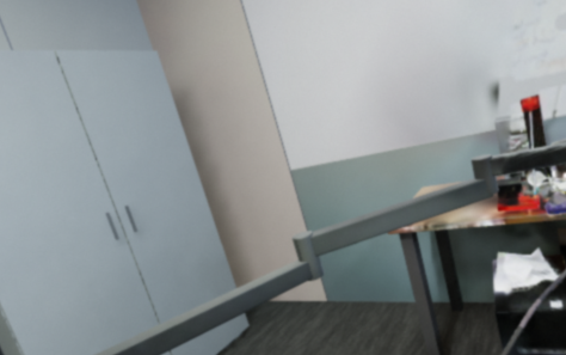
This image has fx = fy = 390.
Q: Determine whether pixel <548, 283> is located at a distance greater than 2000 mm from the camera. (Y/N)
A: N
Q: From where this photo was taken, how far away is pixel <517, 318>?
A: 1101 mm
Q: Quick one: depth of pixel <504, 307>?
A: 1135 mm
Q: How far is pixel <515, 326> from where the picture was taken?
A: 1110 mm
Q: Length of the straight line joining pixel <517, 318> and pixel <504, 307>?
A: 48 mm
